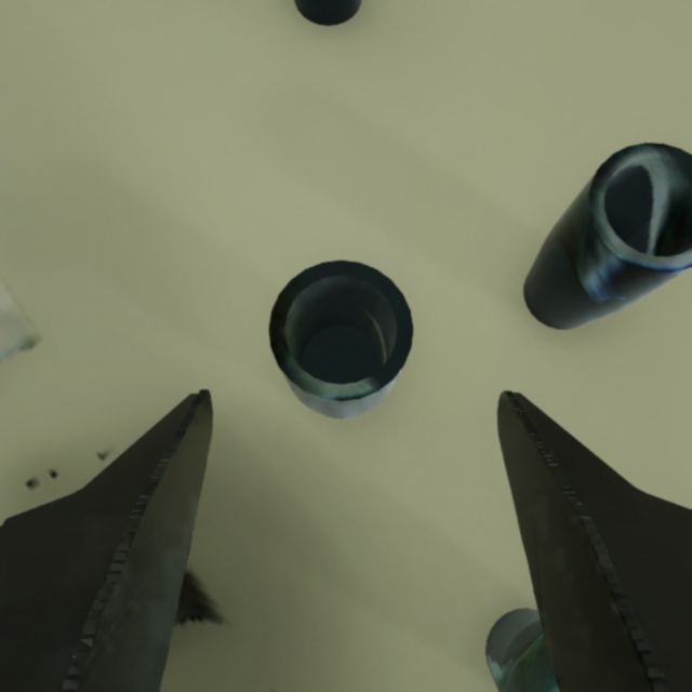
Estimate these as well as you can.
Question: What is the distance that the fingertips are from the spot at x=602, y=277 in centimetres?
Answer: Roughly 5.6 centimeters.

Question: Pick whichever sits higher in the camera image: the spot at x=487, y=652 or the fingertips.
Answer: The fingertips.

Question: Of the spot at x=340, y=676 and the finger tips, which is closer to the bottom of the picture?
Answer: The spot at x=340, y=676.

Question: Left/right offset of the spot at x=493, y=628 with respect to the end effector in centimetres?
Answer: Right by 3.1 centimeters.

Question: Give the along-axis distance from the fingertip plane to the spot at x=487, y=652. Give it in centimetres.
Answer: Roughly 1.4 centimeters.

